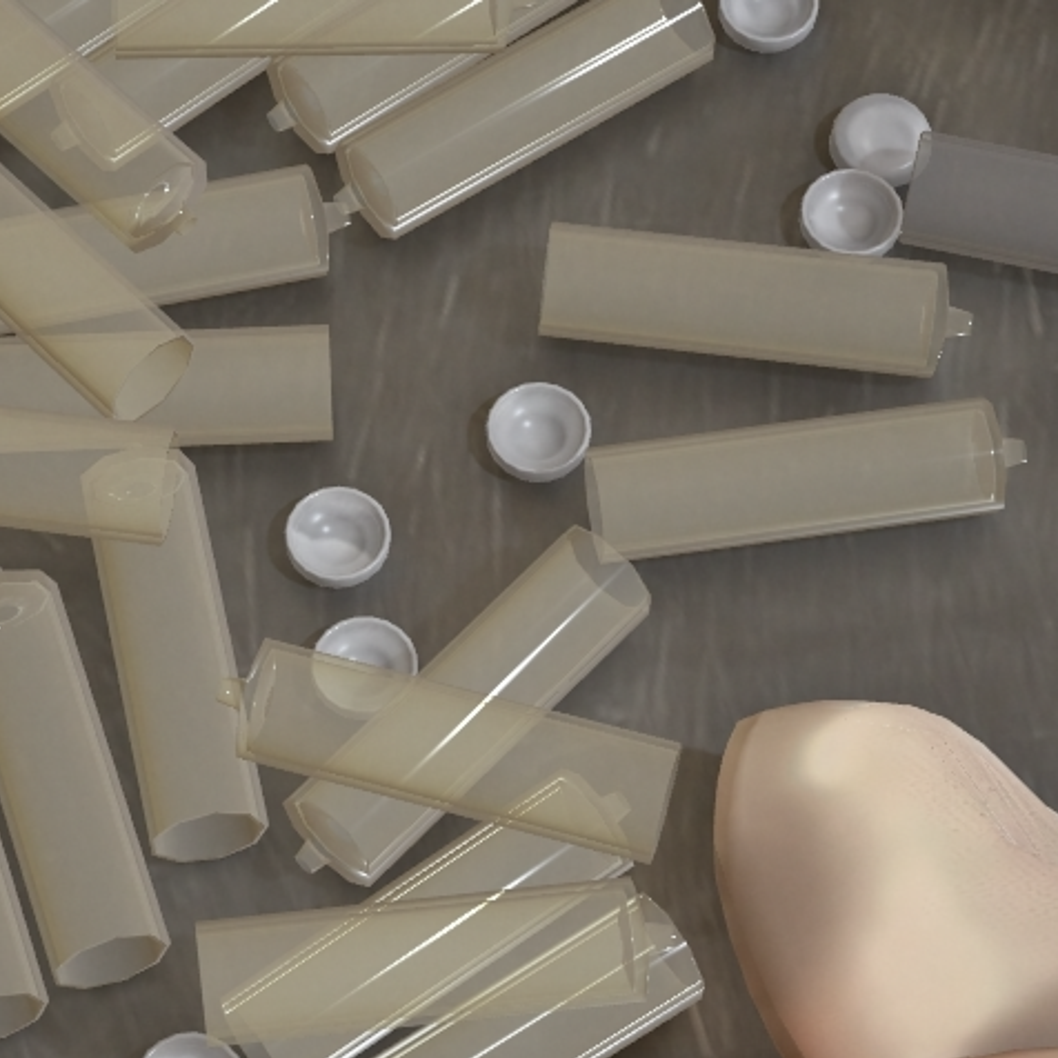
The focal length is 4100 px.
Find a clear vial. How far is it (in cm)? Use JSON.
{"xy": [1045, 216], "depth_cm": 50.7}
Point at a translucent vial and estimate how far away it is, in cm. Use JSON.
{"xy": [412, 719], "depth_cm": 46.4}
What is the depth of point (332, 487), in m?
0.505
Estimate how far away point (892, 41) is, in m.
0.535
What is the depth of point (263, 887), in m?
0.486
